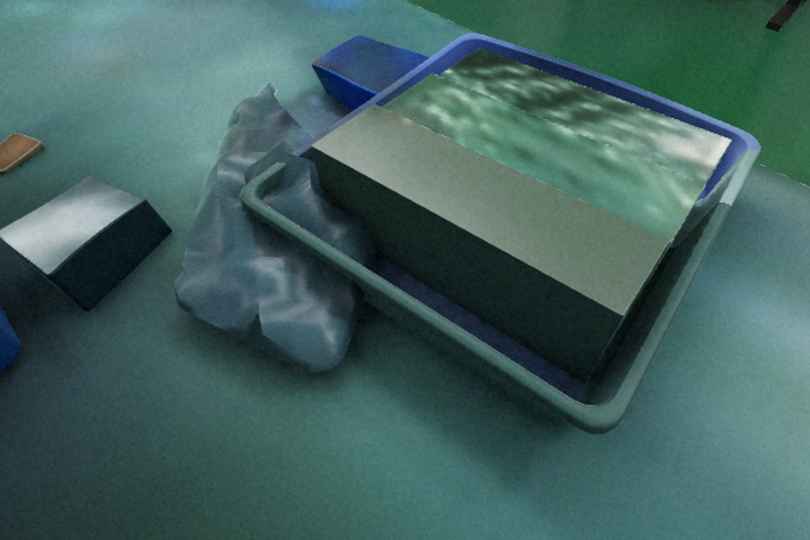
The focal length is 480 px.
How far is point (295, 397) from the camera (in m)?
0.437
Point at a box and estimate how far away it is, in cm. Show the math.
Position in the image: (118, 230)
Opposite edges: (41, 275), (125, 190)
Apparent size = sqrt((125 - 41)^2 + (275 - 190)^2) = 120 px
Physical size ≈ 12.9 cm
Depth = focal length * physical size / apparent size = 480 * 12.9 / 120 = 51.6 cm
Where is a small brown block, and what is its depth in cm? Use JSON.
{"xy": [16, 147], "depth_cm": 64.7}
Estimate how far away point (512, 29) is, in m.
2.486
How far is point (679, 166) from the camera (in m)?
0.492
